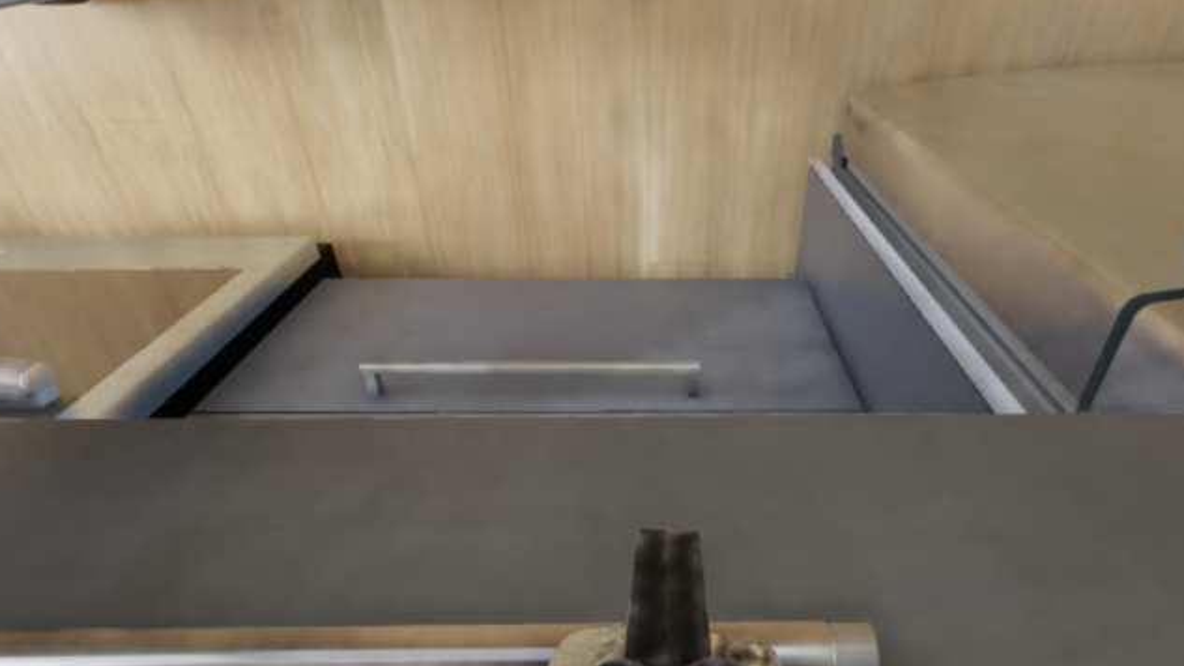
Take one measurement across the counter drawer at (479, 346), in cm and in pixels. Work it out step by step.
Actual size ≈ 66.3 cm
Endpoints: (258, 346), (833, 346)
Size in the image = 833 - 258 = 575 px
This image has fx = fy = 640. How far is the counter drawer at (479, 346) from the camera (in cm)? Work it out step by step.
Distance = focal length × actual size / size in the image = 640 × 66.3 / 575 = 73.8 cm
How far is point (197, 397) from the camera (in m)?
0.656
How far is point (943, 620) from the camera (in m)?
0.173
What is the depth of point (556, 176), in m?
0.880
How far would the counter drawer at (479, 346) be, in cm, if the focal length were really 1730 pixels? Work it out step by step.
Distance = focal length × actual size / size in the image = 1730 × 66.3 / 575 = 199.5 cm
